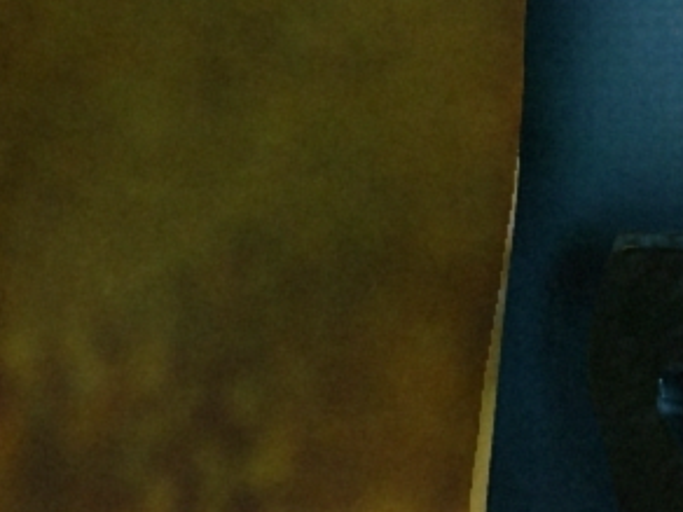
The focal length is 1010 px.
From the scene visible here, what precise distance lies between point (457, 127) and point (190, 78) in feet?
0.062

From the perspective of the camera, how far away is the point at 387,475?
0.074m

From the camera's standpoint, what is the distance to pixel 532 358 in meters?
0.102

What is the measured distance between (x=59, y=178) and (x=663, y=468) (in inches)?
1.90

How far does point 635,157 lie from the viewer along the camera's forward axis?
0.328ft

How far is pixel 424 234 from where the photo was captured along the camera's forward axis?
0.073 meters

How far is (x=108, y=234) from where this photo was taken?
0.228 feet

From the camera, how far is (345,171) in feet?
0.236

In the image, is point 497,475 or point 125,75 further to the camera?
point 497,475

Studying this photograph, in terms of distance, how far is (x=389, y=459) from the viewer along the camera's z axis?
74 mm

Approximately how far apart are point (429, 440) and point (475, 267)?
13 mm

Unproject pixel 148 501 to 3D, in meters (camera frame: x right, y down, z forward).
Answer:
(-0.014, 0.018, 0.072)

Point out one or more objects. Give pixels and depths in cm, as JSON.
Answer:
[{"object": "sponge", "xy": [1, 178], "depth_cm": 6.8}]

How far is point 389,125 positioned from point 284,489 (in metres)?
0.027

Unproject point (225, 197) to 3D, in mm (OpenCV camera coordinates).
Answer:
(-8, -4, 71)

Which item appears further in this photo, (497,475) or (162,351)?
(497,475)

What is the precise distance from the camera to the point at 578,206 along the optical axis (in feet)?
0.328
